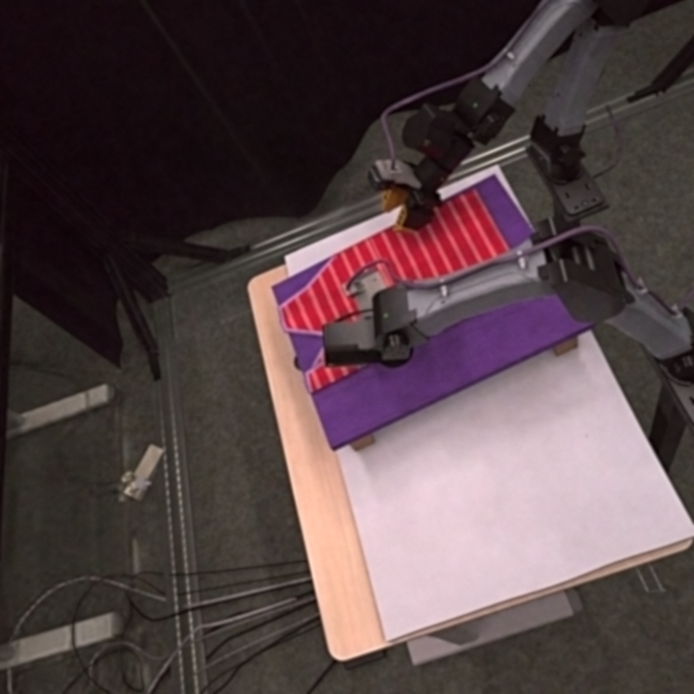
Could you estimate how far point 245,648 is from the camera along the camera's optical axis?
1731mm

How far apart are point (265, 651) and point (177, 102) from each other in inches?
60.50

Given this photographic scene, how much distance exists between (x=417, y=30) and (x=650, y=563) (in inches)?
65.79

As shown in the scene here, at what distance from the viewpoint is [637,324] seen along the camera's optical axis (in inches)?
35.00

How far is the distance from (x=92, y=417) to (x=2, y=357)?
81.8 centimetres

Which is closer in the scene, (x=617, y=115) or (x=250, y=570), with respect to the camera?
(x=250, y=570)

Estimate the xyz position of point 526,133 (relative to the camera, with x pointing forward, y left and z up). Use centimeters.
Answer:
(218.2, -58.5, 69.6)

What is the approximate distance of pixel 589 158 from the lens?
2.090 meters

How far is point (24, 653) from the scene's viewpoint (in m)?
1.898

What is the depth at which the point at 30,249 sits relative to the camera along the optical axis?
6.608 ft

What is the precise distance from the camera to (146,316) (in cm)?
234.0

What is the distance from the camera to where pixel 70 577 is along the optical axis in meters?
2.004

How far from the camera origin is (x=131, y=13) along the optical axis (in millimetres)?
1691

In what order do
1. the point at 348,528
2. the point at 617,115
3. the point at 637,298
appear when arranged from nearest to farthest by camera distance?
1. the point at 637,298
2. the point at 348,528
3. the point at 617,115

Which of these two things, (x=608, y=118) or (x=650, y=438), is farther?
(x=608, y=118)

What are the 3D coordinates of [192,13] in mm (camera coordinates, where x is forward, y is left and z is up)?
(1649, 382, 821)

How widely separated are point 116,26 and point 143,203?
648 mm

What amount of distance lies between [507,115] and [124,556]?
5.334 feet

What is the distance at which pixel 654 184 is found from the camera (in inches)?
78.01

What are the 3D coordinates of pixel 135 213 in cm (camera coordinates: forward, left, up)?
(228.4, 72.1, 45.5)

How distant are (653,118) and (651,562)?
1.344 meters

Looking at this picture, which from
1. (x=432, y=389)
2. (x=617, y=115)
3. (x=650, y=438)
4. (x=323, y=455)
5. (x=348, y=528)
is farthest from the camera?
(x=617, y=115)

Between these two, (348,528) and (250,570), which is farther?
(250,570)
